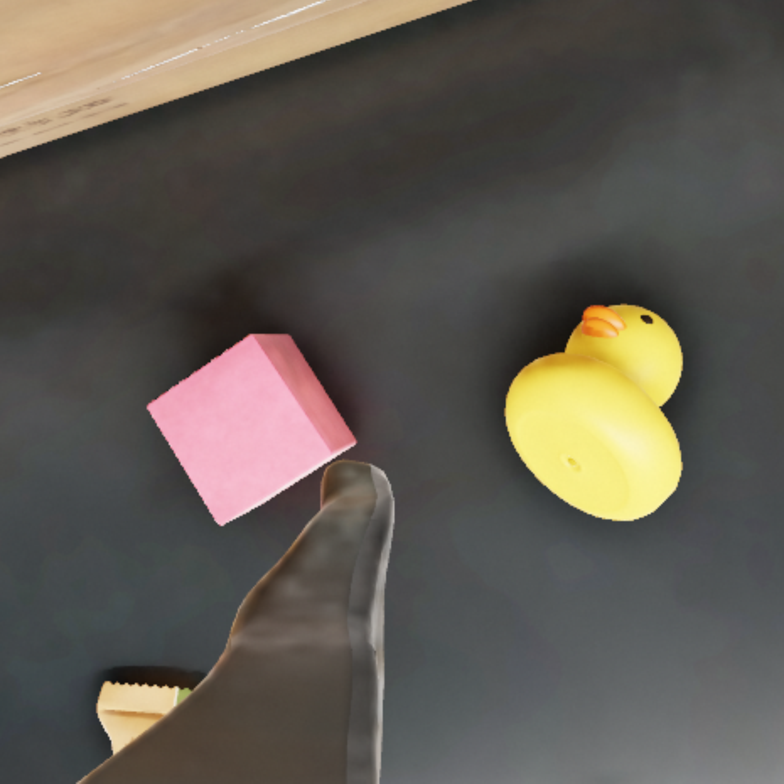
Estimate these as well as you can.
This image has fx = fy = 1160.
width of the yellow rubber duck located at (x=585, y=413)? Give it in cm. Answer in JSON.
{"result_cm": 3.9}
